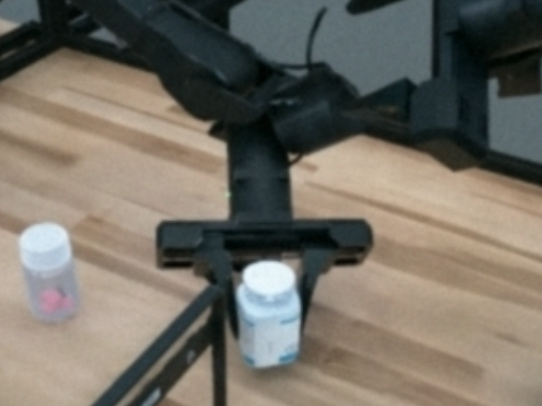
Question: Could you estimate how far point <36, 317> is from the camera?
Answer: Along the camera's viewing axis, point <36, 317> is 23.3 in out.

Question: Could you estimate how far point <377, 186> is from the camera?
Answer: Along the camera's viewing axis, point <377, 186> is 39.6 in out.

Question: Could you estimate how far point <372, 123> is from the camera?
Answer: Along the camera's viewing axis, point <372, 123> is 42.7 in out.

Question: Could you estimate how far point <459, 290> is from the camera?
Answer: Along the camera's viewing axis, point <459, 290> is 33.7 in out.

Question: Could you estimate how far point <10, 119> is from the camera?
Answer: Along the camera's viewing axis, point <10, 119> is 43.8 in out.

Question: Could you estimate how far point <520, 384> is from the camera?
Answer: Along the camera's viewing axis, point <520, 384> is 29.6 in out.

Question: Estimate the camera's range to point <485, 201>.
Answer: The distance between the lens and point <485, 201> is 38.8 in.

